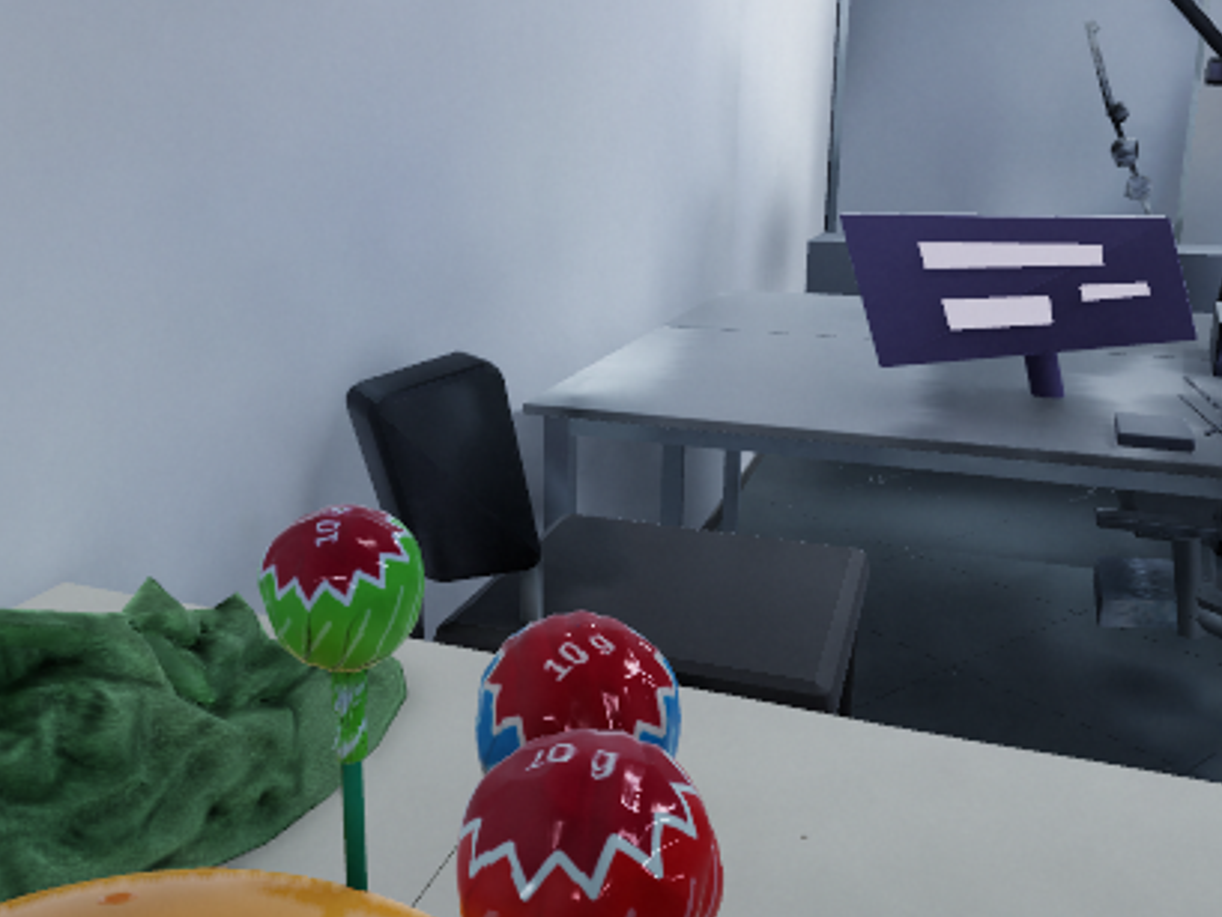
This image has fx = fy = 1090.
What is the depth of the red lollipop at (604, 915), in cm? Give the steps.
Actual size: about 2.5 cm
Edges: (460, 915), (716, 915)
Apparent size = 716 - 460 = 256 px
Distance = focal length * actual size / apparent size = 1090 * 2.5 / 256 = 10.6 cm
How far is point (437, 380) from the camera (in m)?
1.032
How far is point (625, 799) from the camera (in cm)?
10.3
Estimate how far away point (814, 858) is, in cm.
52.3
